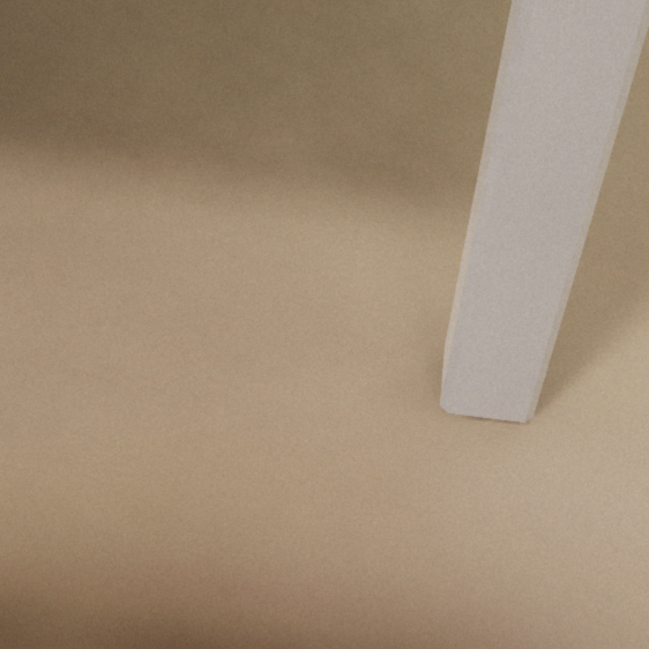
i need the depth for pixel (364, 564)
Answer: approx. 0.650 meters
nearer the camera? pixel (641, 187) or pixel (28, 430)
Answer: pixel (28, 430)
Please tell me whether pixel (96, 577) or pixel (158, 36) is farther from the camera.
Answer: pixel (158, 36)
